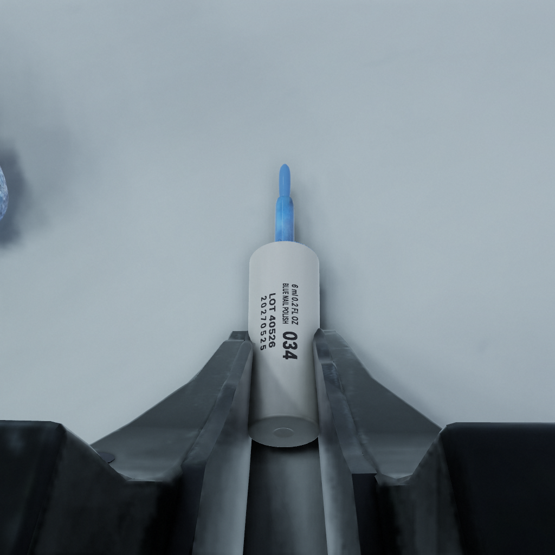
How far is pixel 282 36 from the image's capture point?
0.232 meters

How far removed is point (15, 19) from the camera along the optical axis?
0.805ft

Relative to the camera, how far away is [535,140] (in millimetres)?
195

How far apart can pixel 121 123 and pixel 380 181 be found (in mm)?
84

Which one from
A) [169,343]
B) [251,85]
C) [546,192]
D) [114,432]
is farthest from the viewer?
[251,85]

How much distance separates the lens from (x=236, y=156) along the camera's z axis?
0.196 m

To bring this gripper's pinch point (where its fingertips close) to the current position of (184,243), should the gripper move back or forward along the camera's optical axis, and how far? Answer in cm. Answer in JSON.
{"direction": "forward", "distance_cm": 3.5}

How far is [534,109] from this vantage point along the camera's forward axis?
204 mm

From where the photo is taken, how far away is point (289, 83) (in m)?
0.216

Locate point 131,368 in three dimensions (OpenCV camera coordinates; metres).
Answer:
(-0.034, 0.021, 0.154)

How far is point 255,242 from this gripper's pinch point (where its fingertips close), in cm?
4.1

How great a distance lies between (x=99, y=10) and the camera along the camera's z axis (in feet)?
0.810

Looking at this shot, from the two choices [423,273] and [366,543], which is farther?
[423,273]

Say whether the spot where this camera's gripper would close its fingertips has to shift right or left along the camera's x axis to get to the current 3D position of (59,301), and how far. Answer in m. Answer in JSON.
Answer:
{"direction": "left", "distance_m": 0.057}

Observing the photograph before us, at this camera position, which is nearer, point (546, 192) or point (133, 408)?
point (133, 408)

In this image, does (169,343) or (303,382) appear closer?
(303,382)

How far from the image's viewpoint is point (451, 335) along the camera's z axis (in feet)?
0.513

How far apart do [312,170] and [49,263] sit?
0.255ft

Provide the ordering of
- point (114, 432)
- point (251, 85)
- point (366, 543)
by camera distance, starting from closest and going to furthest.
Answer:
point (366, 543)
point (114, 432)
point (251, 85)

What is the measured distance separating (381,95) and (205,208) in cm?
7.1

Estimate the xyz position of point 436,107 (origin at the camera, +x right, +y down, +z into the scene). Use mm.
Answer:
(50, -53, 206)

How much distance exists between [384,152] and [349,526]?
14.2 cm

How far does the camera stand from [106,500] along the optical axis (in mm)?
44

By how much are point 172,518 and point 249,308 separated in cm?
8.2

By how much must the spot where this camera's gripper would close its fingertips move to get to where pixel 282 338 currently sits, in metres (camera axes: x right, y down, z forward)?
(0.000, 0.002, -0.006)

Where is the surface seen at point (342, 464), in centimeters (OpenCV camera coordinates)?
(0.8, 2.2, 7.7)

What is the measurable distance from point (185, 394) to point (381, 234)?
0.090 meters
